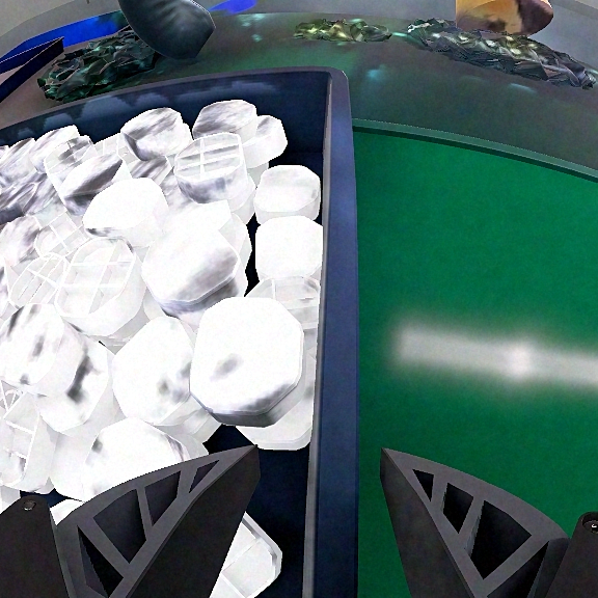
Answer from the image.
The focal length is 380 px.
To center the surface at (422, 350) on the tool axis, the gripper moves 0.051 m to the right and 0.017 m up.
Relative to the end effector, the surface at (175, 384) falls on the left.
From the wrist cam's viewpoint, getting the tool on the surface at (175, 384) means going up.
The axial distance from the jaws to the surface at (422, 350) is 0.092 m.
The camera's distance to the surface at (175, 384) comes out to 0.134 m.
